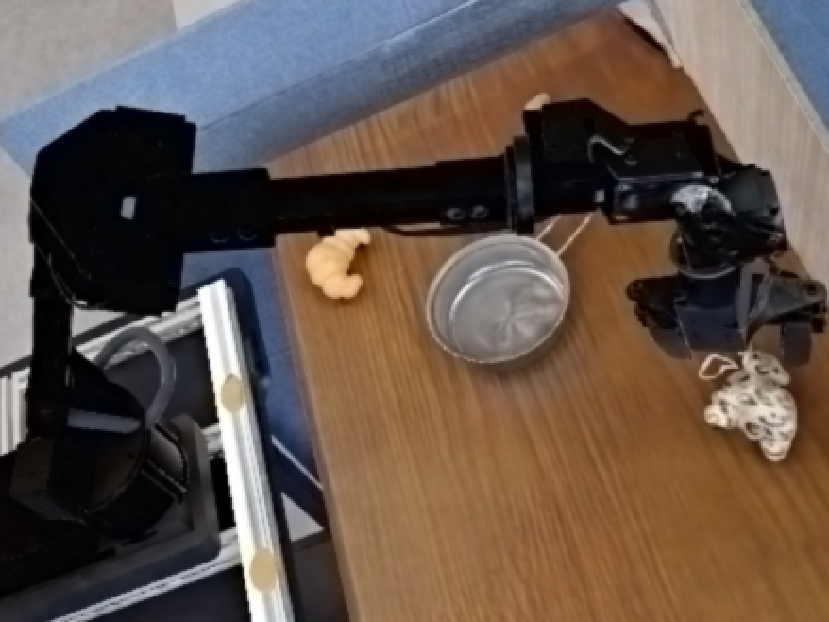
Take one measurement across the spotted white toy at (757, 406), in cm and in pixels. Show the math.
True size: about 4.8 cm
Edges: (744, 434), (779, 363)
Size in pixels = sqrt((779 - 744)^2 + (434 - 363)^2) = 79 px
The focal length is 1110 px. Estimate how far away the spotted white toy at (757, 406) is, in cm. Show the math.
Depth = focal length * true size / size in pixels = 1110 * 4.8 / 79 = 67.4 cm
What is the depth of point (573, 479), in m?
0.70
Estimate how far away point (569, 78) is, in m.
0.87
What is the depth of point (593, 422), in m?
0.71
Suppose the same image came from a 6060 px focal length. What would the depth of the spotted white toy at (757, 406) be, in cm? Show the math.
Depth = focal length * true size / size in pixels = 6060 * 4.8 / 79 = 368.2 cm
